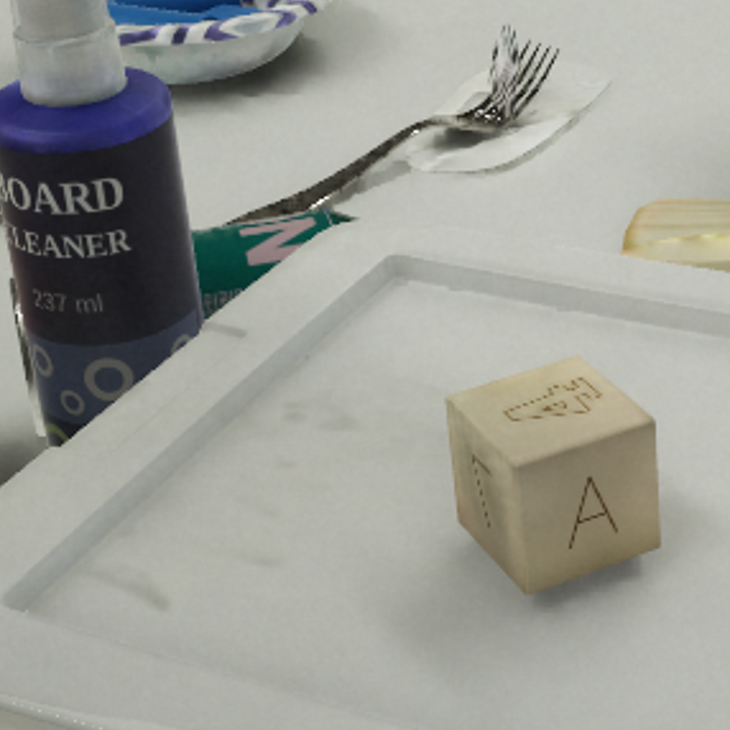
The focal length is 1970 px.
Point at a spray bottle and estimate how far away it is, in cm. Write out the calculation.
Pixel: (85, 65)
Edges: (18, 72), (122, 58)
Apparent span = √((122 - 18)² + (72 - 58)²) = 105 px
Real span ≈ 2.7 cm
Depth = focal length × real span / apparent span = 1970 × 2.7 / 105 = 50.7 cm
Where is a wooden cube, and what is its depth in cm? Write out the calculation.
Pixel: (519, 478)
Edges: (525, 371), (589, 574)
Apparent span = √((589 - 525)² + (574 - 371)²) = 213 px
Real span ≈ 4.1 cm
Depth = focal length × real span / apparent span = 1970 × 4.1 / 213 = 37.9 cm
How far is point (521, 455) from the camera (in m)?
0.359
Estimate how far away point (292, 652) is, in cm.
36.7
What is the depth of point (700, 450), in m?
0.420
